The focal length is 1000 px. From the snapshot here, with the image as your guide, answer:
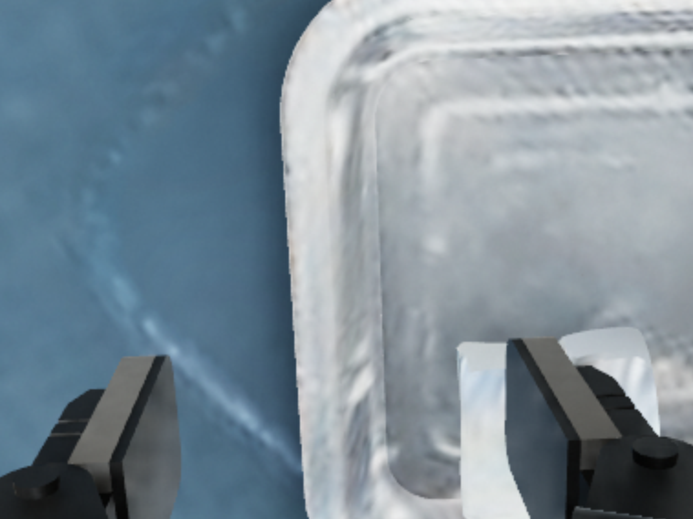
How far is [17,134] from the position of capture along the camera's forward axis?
0.28 meters

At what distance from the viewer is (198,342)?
294mm

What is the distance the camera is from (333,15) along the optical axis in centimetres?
25.0

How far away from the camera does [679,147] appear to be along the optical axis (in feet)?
0.92

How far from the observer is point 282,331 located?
29.4cm

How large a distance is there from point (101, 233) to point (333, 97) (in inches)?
3.12

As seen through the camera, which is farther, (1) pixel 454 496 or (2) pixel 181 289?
(1) pixel 454 496

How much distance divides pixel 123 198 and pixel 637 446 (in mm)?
199

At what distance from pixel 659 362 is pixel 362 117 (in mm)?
116

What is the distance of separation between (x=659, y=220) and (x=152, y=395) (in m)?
0.19

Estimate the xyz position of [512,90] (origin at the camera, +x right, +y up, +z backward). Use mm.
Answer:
(46, 46, -274)

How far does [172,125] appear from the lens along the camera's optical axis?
275 millimetres

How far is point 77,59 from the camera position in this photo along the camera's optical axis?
0.883ft

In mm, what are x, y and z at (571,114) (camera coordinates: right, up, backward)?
(62, 40, -277)

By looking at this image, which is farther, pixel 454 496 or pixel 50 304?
pixel 454 496

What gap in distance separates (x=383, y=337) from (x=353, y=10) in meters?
0.10

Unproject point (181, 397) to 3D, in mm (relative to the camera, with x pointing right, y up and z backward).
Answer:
(-50, -42, -300)

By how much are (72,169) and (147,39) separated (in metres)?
0.04

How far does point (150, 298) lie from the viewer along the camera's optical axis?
29.0 cm

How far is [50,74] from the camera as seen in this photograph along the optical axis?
0.886ft
